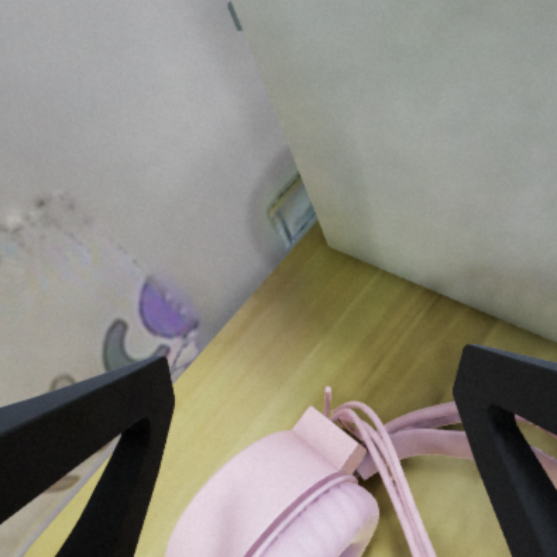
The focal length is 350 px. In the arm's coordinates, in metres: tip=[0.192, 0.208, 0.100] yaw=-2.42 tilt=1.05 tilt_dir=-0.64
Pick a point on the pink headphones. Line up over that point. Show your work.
Pink headphones: pixel (272, 532)
Where the gripper would land: (372, 447)
Offset right in the image ~ -0.034 m
Offset up in the image ~ -0.033 m
Image right, in the arm's axes = (cos(yaw), sin(yaw)) = (cos(-2.42), sin(-2.42)) = (-0.751, -0.661)
Image up, in the arm's axes = (-sin(yaw), cos(yaw)) = (0.661, -0.751)
Move = offset right * image right + offset up * image up = -0.034 * (-0.751, -0.661) + (-0.033) * (0.661, -0.751) = (0.004, 0.047) m
Goal = tip + move = (0.192, 0.208) + (0.004, 0.047) = (0.196, 0.255) m
Distance to move = sqrt(0.004**2 + 0.047**2) = 0.047 m
Lined up before moving (within 0.02 m)? 0.047 >= 0.02, so no
